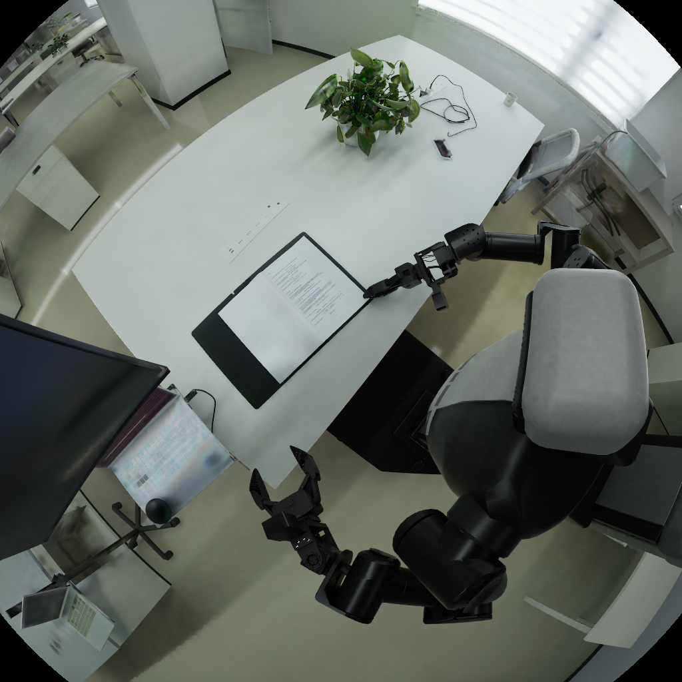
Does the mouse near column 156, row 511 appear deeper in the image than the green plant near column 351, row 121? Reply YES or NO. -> NO
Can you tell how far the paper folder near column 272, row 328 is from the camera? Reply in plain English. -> From the viewpoint of this photo, the paper folder near column 272, row 328 is 88.2 centimeters away.
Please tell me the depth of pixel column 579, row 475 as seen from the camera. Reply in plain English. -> Looking through the camera, pixel column 579, row 475 is about 24.6 centimeters away.
